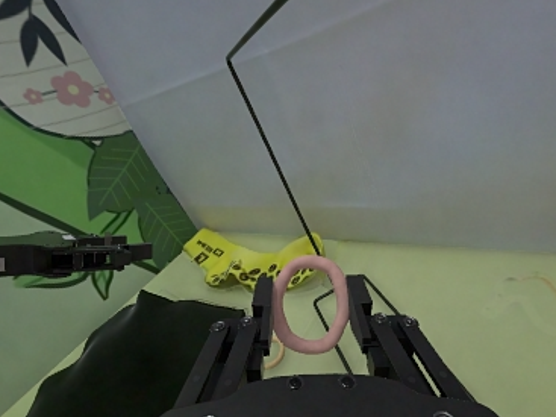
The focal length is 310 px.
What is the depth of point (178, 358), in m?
0.359
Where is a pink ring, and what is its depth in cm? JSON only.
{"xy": [300, 263], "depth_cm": 14.3}
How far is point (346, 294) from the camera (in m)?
0.138
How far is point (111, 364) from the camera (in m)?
0.391
